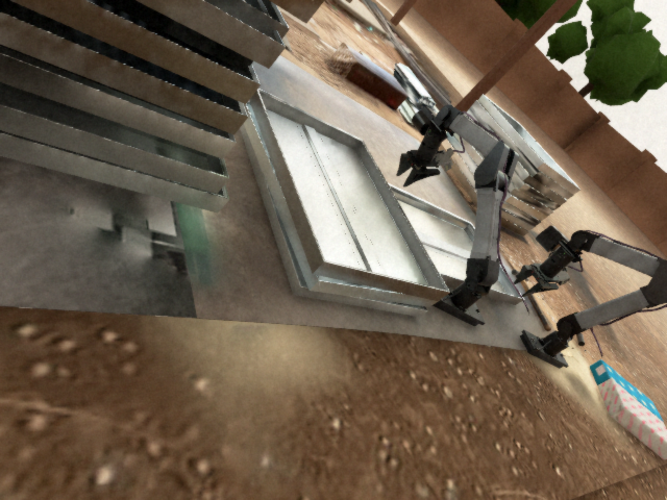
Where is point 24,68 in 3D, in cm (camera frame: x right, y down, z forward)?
(-38.3, -22.6, 58.4)

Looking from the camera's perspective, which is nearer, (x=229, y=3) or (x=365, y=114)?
(x=229, y=3)

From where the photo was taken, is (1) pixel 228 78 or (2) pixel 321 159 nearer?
(1) pixel 228 78

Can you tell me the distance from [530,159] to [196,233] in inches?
71.14

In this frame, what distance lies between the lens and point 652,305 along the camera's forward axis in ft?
4.39

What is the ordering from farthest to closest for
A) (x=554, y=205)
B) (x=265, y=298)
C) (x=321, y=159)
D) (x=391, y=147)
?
(x=554, y=205) > (x=391, y=147) > (x=321, y=159) > (x=265, y=298)

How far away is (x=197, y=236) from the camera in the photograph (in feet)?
2.81

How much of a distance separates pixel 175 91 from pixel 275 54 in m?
0.15

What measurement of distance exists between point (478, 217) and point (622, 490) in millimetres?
853

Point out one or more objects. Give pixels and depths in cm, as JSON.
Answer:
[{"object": "tray", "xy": [299, 289], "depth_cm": 89.2}]

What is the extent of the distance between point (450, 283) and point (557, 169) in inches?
57.84

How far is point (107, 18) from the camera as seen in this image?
575mm

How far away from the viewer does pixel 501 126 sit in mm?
2354

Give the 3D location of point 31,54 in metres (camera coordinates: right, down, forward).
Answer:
(-0.369, -0.239, 0.575)

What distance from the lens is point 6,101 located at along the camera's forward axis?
658mm

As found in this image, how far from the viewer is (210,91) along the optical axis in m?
0.81

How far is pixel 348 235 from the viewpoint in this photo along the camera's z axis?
1058mm

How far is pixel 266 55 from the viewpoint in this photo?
65.8cm
